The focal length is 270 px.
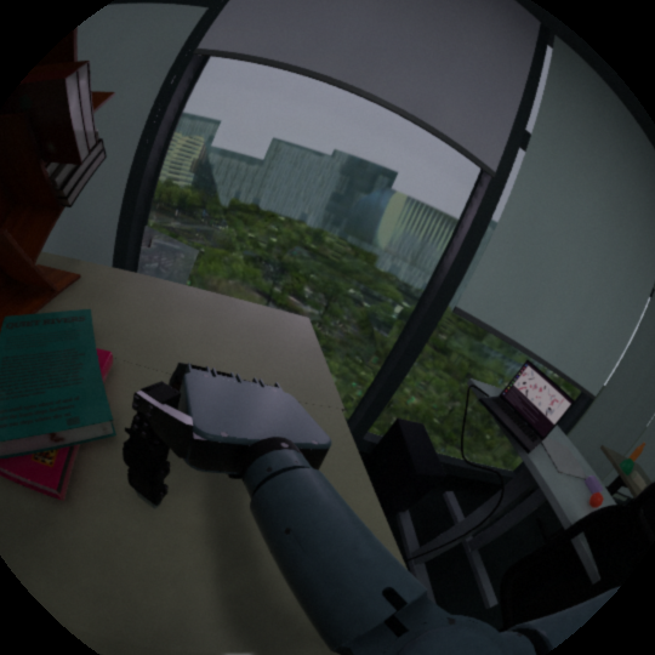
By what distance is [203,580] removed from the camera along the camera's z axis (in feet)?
0.513

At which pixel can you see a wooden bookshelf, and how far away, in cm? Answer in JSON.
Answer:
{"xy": [36, 286], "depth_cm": 34.4}

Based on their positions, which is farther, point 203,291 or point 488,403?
point 488,403

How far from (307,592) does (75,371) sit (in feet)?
1.128

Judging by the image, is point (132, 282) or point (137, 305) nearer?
point (137, 305)

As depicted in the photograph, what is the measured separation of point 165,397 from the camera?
0.450 feet

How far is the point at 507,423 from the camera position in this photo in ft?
2.363

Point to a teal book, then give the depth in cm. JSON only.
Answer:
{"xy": [41, 413], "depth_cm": 15.7}

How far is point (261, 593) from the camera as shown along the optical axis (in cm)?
16.7

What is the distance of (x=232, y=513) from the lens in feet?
0.787

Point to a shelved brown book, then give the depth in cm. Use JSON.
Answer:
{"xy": [91, 144], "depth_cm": 23.9}

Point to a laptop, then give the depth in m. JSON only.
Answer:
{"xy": [531, 419], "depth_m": 0.775}

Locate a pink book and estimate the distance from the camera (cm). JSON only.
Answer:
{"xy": [52, 474], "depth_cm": 13.6}

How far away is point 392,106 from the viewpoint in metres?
0.720

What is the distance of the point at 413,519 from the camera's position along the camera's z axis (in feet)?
3.745

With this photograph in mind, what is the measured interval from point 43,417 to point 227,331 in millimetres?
430

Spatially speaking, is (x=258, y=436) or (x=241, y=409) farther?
(x=241, y=409)

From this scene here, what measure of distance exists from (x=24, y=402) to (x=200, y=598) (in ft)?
0.892

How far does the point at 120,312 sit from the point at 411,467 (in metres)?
1.177

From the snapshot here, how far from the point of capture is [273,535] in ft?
0.310

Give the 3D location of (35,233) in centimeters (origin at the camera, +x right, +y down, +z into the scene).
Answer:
(-54.9, -18.3, 27.0)

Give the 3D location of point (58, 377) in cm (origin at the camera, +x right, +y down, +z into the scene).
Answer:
(-31.9, 5.8, 20.3)

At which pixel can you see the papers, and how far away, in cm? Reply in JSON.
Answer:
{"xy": [558, 454], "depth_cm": 67.5}
